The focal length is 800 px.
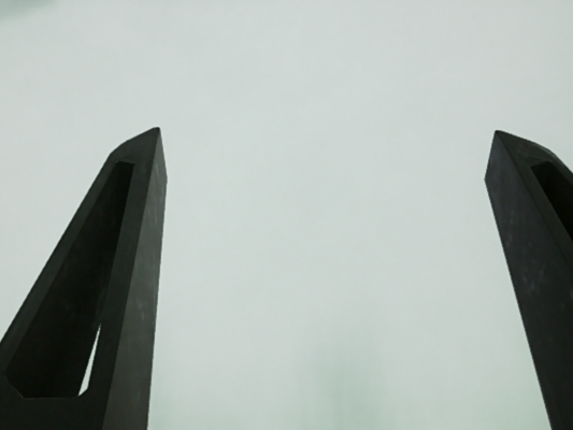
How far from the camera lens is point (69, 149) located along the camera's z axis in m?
0.308

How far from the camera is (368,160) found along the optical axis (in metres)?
0.257

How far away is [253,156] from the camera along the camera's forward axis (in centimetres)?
27.4

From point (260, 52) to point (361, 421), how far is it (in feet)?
0.484

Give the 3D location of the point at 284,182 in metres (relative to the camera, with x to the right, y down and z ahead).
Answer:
(-0.001, -0.011, 0.264)

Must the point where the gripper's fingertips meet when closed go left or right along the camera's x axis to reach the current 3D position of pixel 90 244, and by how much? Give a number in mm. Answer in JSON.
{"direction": "left", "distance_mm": 32}

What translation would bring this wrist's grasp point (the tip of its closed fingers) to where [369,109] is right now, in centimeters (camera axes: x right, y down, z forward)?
(2.1, -2.6, 14.1)

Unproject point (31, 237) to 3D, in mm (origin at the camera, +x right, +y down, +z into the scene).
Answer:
(-92, 8, 290)

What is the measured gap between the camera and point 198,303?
25.0 cm

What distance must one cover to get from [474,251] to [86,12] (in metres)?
0.211

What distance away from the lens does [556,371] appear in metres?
0.099

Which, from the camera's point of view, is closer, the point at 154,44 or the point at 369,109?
the point at 369,109

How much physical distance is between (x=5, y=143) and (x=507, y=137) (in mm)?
250

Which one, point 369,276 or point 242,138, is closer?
point 369,276

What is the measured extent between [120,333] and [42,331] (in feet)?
0.035

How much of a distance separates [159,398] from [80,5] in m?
0.196

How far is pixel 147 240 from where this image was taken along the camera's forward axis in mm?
106

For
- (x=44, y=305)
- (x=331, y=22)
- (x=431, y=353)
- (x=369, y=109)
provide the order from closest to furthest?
1. (x=44, y=305)
2. (x=431, y=353)
3. (x=369, y=109)
4. (x=331, y=22)

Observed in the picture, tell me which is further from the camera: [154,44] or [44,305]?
[154,44]

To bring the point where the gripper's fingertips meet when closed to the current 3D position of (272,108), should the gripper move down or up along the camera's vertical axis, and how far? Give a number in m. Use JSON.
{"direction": "up", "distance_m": 0.028}

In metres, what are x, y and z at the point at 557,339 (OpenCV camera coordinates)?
(0.033, 0.015, 0.099)

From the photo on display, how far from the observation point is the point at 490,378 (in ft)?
0.681

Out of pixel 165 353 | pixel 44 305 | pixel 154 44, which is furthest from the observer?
pixel 154 44

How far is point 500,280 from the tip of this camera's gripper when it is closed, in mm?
110

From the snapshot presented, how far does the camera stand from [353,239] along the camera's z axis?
24.4cm

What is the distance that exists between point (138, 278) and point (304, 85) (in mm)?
196

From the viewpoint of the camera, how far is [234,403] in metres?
0.228
